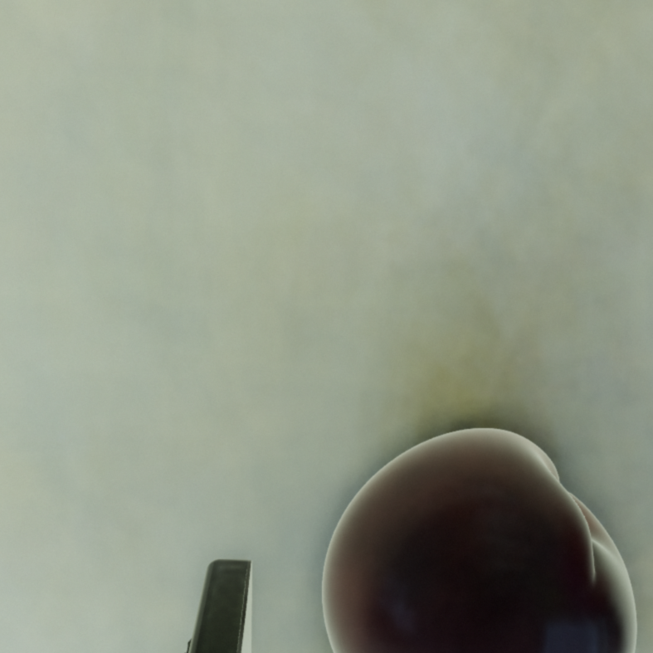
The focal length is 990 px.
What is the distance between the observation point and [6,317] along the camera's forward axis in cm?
18.9

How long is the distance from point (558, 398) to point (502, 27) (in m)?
0.072

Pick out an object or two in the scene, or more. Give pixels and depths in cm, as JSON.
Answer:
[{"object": "dark purple plum", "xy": [544, 640], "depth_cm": 14.4}]

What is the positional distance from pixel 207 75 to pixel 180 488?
0.080 meters

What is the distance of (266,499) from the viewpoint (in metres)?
0.196

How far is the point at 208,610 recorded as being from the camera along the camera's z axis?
0.136 meters

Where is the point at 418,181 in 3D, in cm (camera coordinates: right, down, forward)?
(1.7, -2.7, 18.6)

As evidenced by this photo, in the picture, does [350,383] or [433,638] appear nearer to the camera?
[433,638]

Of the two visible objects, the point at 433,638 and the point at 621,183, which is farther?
the point at 621,183

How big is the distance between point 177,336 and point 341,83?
0.187 feet

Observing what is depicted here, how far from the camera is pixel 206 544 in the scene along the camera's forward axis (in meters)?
0.198

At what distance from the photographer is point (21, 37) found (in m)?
0.179

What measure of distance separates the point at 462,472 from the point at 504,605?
22mm

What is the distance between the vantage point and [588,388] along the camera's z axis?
0.194m

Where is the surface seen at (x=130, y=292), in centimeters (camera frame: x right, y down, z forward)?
(-3.7, -0.6, 18.8)

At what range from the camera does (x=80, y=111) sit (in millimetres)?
182

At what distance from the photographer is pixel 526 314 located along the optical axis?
191 mm
